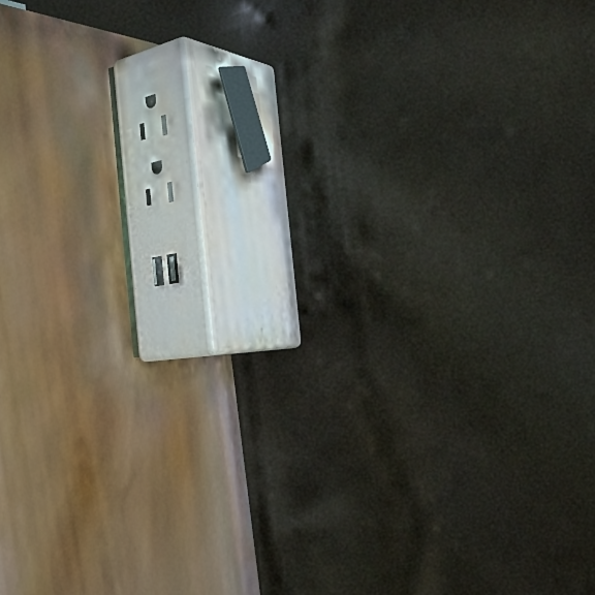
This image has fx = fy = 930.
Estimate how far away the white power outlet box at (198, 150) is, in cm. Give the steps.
Actual size ≈ 13.8 cm
Edge pixels: (188, 38), (217, 355)
Apparent size = sqrt((217 - 188)^2 + (355 - 38)^2) = 318 px
Depth = focal length * actual size / apparent size = 930 * 13.8 / 318 = 40.4 cm
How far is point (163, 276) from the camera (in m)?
0.41
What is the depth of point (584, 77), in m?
0.40
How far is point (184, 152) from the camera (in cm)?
40.2
